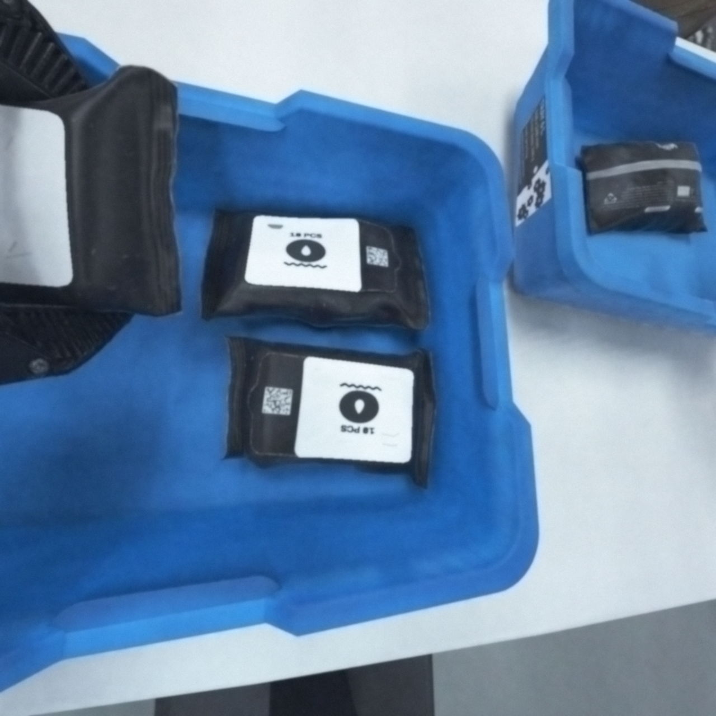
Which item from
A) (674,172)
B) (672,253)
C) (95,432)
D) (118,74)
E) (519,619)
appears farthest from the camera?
(672,253)

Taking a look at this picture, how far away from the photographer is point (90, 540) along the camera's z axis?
0.493 feet

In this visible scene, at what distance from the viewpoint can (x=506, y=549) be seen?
145mm

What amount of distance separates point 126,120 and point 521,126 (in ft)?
0.975

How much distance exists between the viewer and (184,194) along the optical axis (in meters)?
0.193

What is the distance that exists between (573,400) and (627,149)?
0.232 m

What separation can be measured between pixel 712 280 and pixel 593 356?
0.612 feet

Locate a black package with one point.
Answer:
(627, 198)

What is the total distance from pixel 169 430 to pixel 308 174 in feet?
0.567

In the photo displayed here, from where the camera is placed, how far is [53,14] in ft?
0.679

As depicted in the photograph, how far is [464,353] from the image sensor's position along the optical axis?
0.185 meters

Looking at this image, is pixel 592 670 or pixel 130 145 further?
pixel 592 670

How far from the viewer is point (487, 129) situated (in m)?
0.284

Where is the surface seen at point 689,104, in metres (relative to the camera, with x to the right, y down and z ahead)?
(0.304, -0.232, 0.286)

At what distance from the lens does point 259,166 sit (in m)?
0.179

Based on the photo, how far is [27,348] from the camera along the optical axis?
0.327 feet

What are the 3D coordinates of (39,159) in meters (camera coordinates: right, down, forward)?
(-0.101, -0.063, 0.099)

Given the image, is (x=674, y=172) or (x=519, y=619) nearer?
(x=519, y=619)
